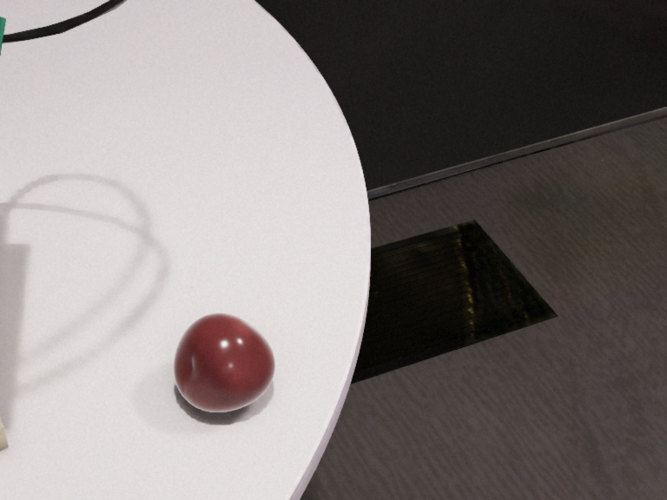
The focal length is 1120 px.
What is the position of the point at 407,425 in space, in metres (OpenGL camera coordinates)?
(0.104, -0.247, -1.575)

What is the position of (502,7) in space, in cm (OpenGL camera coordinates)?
(27.1, 39.0, -179.8)

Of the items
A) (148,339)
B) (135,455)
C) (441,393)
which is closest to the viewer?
(135,455)

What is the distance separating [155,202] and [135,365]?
14.3 centimetres

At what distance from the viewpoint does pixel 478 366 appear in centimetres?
166.8

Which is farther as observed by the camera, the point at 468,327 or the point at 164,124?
the point at 468,327

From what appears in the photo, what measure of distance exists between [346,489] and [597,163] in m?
0.89

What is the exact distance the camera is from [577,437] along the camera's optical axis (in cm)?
157.9

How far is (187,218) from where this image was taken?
729 mm

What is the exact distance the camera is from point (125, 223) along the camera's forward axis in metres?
0.72

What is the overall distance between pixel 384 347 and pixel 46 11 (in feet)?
2.96

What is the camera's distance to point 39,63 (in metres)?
0.85

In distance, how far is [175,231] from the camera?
719mm

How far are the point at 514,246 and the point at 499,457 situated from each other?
45.1cm

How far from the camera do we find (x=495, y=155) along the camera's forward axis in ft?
6.63

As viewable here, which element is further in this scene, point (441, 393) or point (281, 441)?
point (441, 393)

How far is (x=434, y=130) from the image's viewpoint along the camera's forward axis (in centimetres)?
190.7
